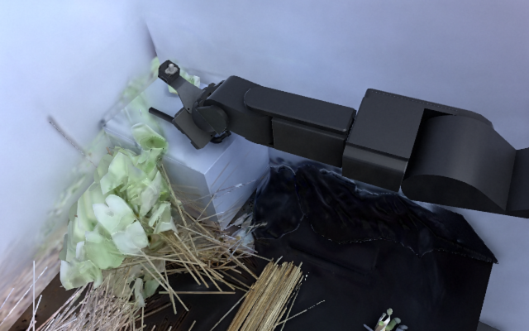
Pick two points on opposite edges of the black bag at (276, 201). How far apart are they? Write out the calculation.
Real span ≈ 10.0 cm
Endpoints: (254, 200), (299, 203)
Span in pixels = √((299 − 254)² + (203 − 200)²) = 45 px
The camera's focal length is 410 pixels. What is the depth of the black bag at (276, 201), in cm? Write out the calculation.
Depth = focal length × real span / span in pixels = 410 × 10.0 / 45 = 91.1 cm
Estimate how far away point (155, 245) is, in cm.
70.9
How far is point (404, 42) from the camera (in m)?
0.56
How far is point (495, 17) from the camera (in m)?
0.48
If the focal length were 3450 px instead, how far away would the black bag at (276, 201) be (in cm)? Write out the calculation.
Depth = focal length × real span / span in pixels = 3450 × 10.0 / 45 = 766.7 cm
